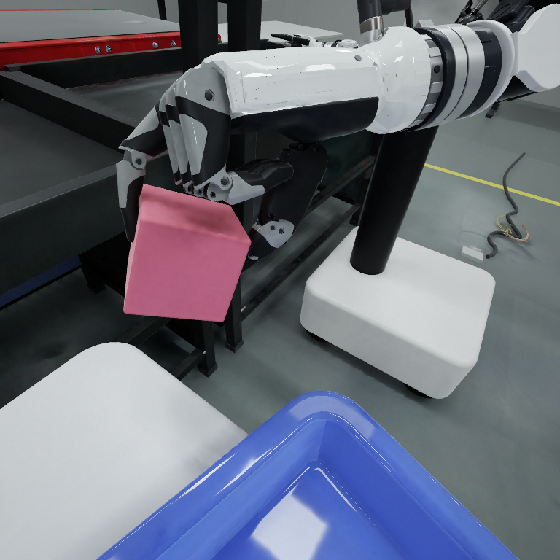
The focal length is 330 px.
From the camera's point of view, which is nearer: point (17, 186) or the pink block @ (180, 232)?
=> The pink block @ (180, 232).
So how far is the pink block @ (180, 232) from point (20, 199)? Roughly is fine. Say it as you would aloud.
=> Forty centimetres.
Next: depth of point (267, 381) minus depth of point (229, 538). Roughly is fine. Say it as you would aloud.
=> Ninety-one centimetres.
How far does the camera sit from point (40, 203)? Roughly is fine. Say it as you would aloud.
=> Forty-three centimetres.
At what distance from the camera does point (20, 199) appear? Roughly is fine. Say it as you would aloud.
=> Forty-three centimetres.
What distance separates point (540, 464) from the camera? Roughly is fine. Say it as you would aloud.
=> Ninety-nine centimetres.
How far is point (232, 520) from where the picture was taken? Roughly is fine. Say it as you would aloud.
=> Nineteen centimetres.
